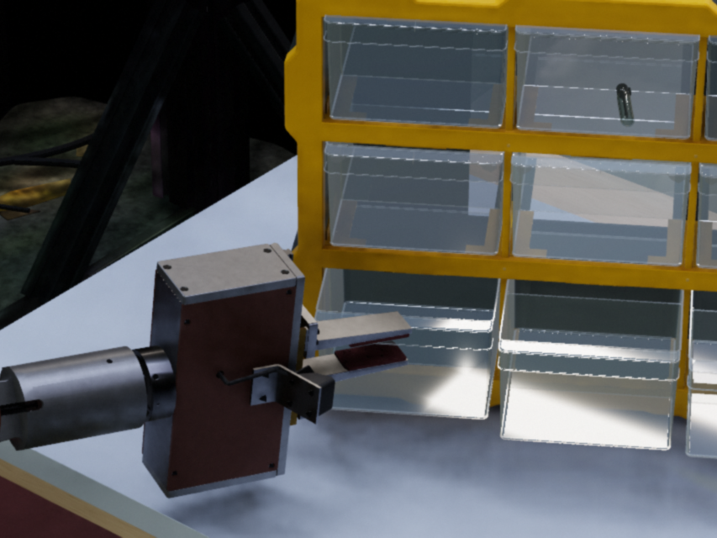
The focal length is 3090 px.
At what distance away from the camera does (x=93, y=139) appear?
3.318 metres

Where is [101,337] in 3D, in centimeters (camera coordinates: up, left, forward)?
(-4.9, 18.2, 219.1)

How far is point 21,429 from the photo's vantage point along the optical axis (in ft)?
6.202

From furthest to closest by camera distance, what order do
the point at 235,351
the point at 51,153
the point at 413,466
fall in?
the point at 51,153
the point at 413,466
the point at 235,351

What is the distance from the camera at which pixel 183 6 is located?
3.314m

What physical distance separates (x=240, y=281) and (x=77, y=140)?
1.761 metres

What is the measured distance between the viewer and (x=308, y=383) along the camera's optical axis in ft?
6.338

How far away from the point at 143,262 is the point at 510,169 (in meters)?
0.374

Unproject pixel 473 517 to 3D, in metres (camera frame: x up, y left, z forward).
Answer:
(-0.161, -0.075, 2.002)

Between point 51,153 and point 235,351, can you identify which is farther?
point 51,153

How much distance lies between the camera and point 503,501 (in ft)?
6.619

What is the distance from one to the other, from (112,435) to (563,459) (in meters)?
0.304

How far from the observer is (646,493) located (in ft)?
6.647

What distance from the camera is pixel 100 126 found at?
3319 mm

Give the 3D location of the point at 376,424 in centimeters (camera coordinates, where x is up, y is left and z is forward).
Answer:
(-10.6, -1.3, 209.5)

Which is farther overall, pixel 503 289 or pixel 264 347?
pixel 503 289

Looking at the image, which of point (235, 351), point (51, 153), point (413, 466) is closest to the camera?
point (235, 351)

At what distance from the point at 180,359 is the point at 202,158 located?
60.63 inches

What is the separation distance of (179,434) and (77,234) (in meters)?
1.371

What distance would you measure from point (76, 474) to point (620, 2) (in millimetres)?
477

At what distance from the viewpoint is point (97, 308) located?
2.225 m

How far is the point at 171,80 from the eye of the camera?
333.4 centimetres

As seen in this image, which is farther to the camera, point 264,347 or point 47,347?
point 47,347
